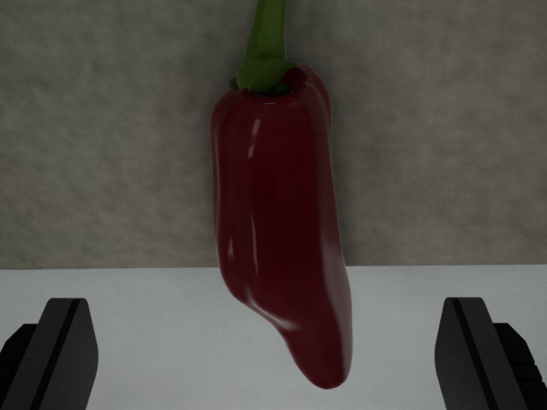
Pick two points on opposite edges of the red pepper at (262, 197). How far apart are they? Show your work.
Real size ≈ 3.9 cm
Endpoints: (212, 203), (334, 190)
Apparent size = sqrt((334 - 212)^2 + (203 - 190)^2) = 123 px
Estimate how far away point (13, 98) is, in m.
0.206
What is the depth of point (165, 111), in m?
0.209
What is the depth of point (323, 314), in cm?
22.2
